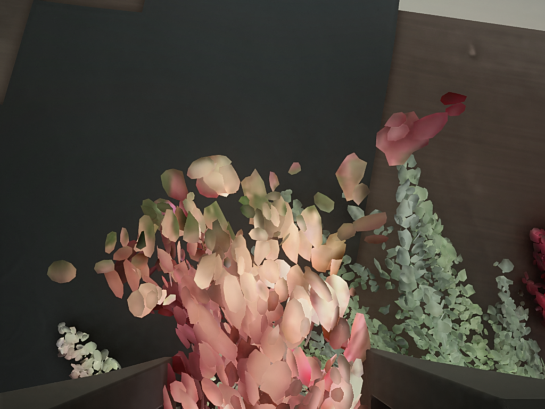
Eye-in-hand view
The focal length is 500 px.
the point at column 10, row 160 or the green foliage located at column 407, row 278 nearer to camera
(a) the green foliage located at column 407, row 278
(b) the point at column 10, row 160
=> a
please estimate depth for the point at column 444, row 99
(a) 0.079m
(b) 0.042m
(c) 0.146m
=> c
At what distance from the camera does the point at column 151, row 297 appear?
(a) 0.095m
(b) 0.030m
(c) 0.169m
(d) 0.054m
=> a
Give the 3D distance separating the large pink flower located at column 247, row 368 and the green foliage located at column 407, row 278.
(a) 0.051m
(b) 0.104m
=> b
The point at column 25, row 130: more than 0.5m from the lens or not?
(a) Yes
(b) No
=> b
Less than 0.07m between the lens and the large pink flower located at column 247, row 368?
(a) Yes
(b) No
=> b
